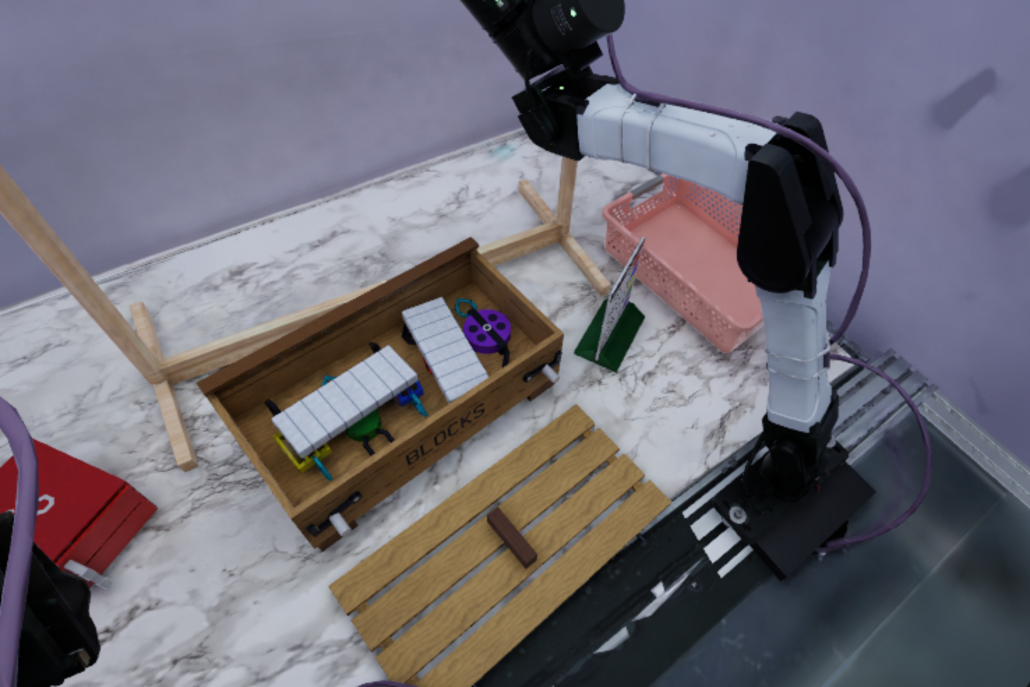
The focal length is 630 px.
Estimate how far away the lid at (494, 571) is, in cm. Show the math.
Physical size: about 35.7 cm
Endpoints: (376, 659), (637, 467)
Apparent size = sqrt((637 - 376)^2 + (659 - 467)^2) = 324 px
Depth = focal length * physical size / apparent size = 630 * 35.7 / 324 = 69.4 cm
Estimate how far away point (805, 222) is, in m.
0.517
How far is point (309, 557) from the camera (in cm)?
70.4
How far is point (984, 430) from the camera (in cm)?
91.6
